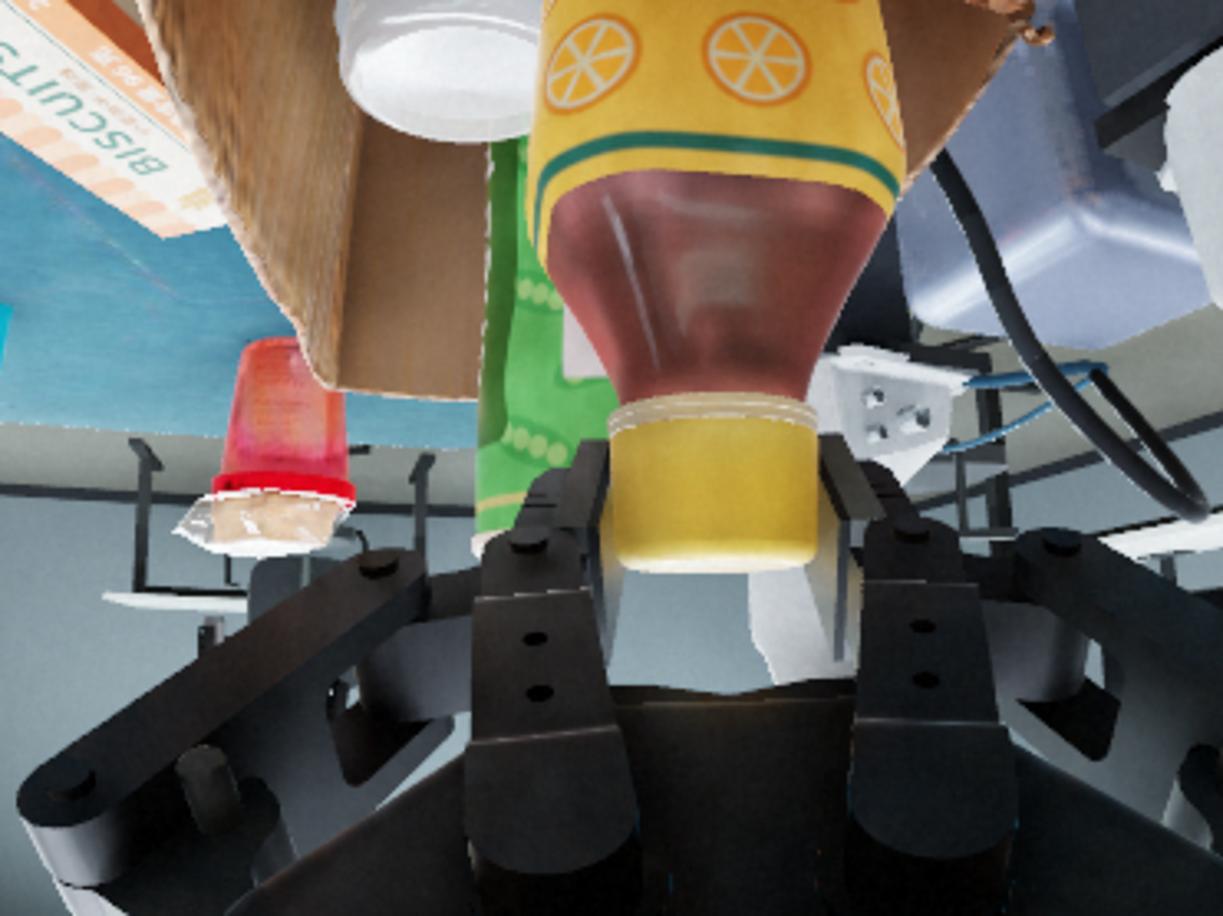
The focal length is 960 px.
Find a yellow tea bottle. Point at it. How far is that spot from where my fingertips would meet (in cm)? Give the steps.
Where the fingertips would meet: pixel (713, 504), depth ≈ 15.6 cm
Yellow tea bottle: pixel (782, 189), depth ≈ 12.7 cm
Ahead = object depth - fingertip depth = 12.7 - 15.6 = -2.9 cm
Right of the fingertips ≈ 0.9 cm
Down from the fingertips ≈ -4.5 cm
Straight-line distance = √(ahead² + right² + down²) = √((-2.9)² + 0.9² + (-4.5)²) = 5.4 cm
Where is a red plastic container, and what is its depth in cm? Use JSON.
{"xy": [281, 377], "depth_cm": 66.5}
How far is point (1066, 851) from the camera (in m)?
0.065
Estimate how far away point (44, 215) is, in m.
0.452
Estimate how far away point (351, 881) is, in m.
0.065
